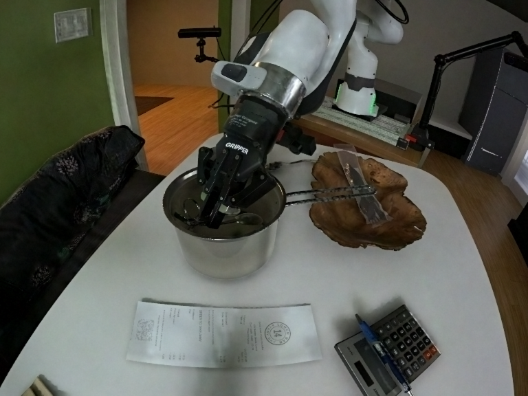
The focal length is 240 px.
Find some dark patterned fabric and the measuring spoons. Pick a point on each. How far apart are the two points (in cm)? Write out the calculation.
Dark patterned fabric: pixel (45, 218), depth ~ 51.6 cm
Measuring spoons: pixel (193, 221), depth ~ 30.8 cm
Offset across the image ~ 55.9 cm
Depth offset = 51.6 - 30.8 = 20.8 cm
Straight-line distance = sqrt(offset across the image**2 + depth offset**2) = sqrt(55.9**2 + 20.8**2) = 59.6 cm
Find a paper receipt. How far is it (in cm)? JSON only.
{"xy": [256, 343], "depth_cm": 26.6}
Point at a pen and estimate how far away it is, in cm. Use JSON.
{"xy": [381, 352], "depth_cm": 22.9}
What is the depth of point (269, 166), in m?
0.584
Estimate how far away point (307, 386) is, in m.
0.223
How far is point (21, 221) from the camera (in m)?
0.435
